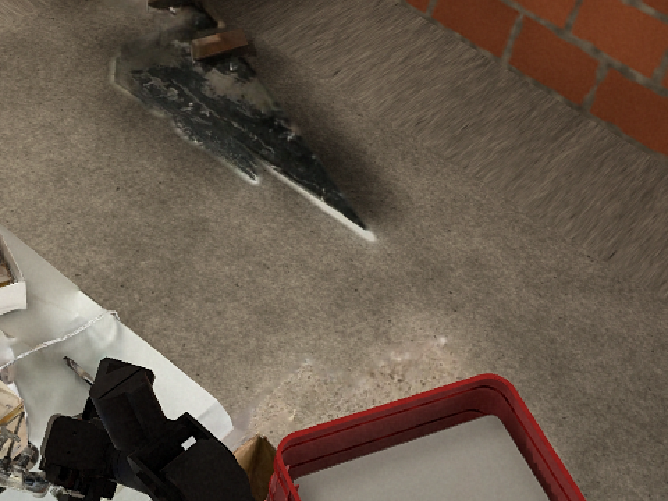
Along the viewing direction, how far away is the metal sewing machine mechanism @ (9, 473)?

1.18 metres

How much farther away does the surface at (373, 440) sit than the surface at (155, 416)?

0.45 metres

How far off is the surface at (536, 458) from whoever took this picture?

1.45 metres

